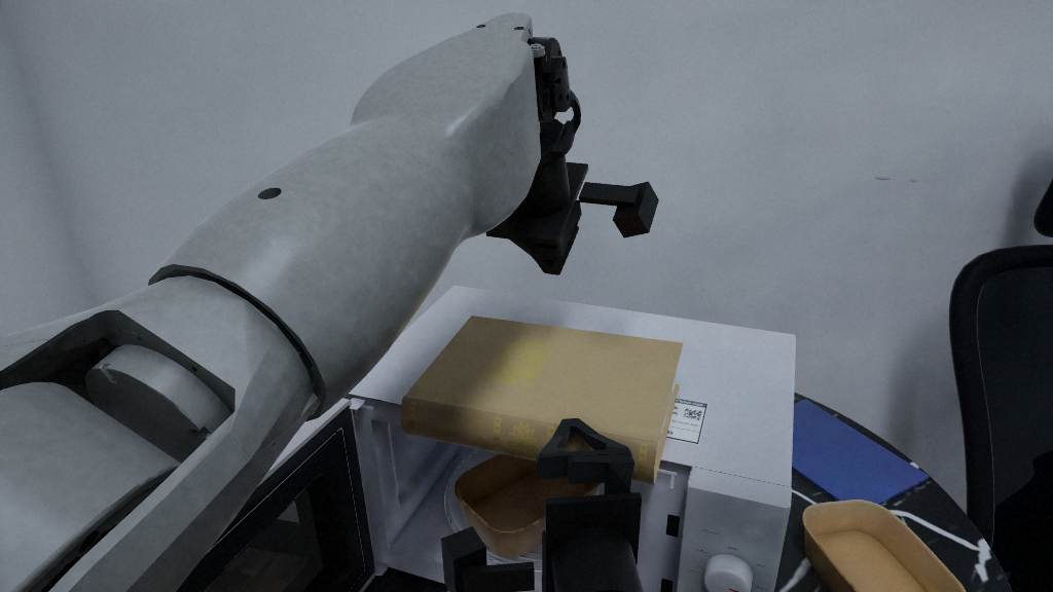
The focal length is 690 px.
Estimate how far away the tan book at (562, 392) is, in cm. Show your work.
True span ≈ 22.9 cm
Edge pixels: (429, 365), (672, 415)
Apparent span = sqrt((672 - 429)^2 + (415 - 365)^2) = 248 px
Distance = focal length * true span / apparent span = 690 * 22.9 / 248 = 63.7 cm
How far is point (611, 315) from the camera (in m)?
0.834
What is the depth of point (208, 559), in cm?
53.4
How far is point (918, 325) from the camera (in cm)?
117.9
